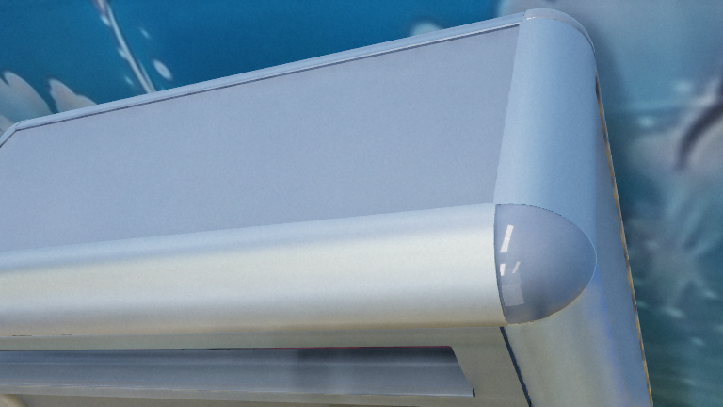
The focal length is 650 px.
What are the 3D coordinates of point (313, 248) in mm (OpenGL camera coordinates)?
(-10, -9, -128)

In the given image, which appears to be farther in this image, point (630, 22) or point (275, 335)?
point (630, 22)

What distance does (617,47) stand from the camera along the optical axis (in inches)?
7.36

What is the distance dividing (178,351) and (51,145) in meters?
0.095

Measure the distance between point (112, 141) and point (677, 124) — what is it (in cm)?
17.5

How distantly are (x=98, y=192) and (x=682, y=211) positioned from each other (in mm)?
191

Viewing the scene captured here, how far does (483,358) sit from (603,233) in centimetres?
4.7

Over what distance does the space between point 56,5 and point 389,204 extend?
0.246 metres

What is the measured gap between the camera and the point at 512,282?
11.1 cm

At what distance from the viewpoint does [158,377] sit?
0.555ft

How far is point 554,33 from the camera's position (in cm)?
15.6

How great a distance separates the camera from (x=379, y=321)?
0.409 ft

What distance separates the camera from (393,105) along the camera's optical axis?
15.7 cm

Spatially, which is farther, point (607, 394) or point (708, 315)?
point (708, 315)

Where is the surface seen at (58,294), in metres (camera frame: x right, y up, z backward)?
(-0.073, -0.022, -0.155)

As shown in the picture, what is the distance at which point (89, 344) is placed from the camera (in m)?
0.164

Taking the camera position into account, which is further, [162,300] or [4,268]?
[4,268]

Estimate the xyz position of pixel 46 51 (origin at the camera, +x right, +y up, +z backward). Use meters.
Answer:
(-0.166, 0.080, -0.339)

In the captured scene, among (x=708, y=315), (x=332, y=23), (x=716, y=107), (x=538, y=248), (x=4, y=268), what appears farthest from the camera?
(x=708, y=315)

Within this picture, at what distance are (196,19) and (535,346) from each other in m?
0.201

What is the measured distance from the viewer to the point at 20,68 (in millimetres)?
366

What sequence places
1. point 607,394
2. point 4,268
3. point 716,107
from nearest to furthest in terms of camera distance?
point 607,394, point 4,268, point 716,107

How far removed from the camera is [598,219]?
14.1 centimetres
